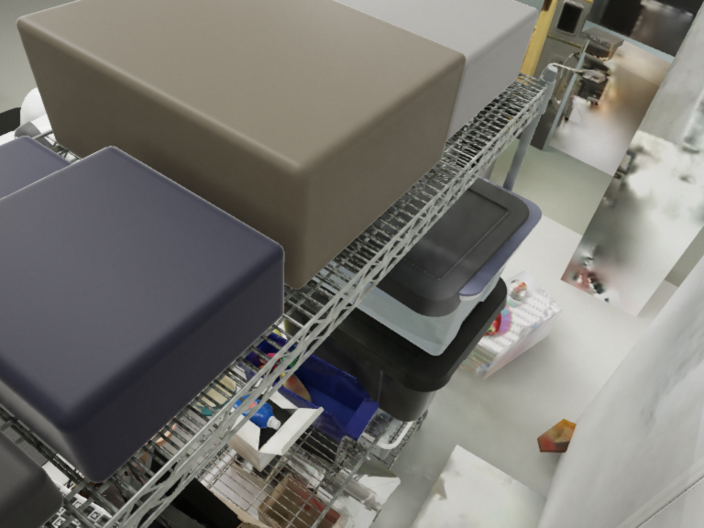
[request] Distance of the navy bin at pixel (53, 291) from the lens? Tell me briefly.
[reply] Looks like 51.6 cm.
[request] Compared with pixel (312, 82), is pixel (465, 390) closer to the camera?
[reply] no
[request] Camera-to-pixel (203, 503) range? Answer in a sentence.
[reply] Its depth is about 110.5 cm.
